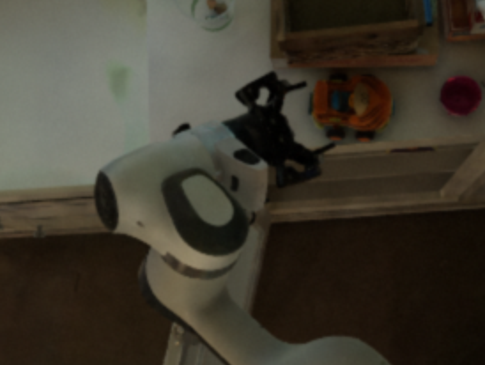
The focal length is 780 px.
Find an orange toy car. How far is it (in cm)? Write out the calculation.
Position in the image: (354, 103)
Opposite edges: (310, 104), (394, 109)
Apparent size = sqrt((394 - 310)**2 + (109 - 104)**2) = 84 px
Actual size ~ 12.3 cm
Depth = focal length * actual size / apparent size = 780 * 12.3 / 84 = 114.2 cm
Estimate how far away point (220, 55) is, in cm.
122.2
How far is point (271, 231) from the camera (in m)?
2.255
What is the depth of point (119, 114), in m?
1.444
